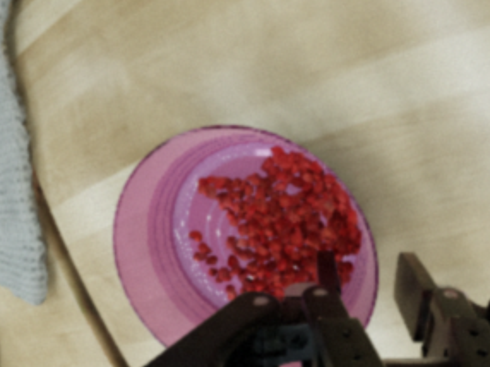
Which one are the fingertips closer to: the red pebbles near column 297, row 158 or the surface at column 93, row 144? The red pebbles near column 297, row 158
The surface at column 35, row 223: offset from the fingertips, in the hand frame? [cm] 20.1 centimeters left, then 0.4 centimeters up, then 6.3 centimeters forward
